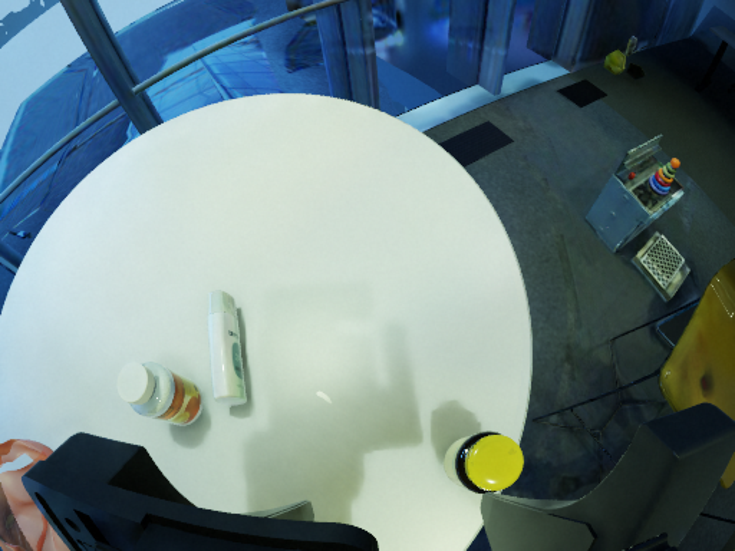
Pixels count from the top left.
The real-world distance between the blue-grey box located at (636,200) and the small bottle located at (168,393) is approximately 1.762 m.
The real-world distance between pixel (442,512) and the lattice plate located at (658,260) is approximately 1.872 m.
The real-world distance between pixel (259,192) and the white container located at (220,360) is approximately 0.263 m.
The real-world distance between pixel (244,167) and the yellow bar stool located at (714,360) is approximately 1.165 m.
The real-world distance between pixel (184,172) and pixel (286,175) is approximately 0.196 m.
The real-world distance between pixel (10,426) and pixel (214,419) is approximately 0.415 m.
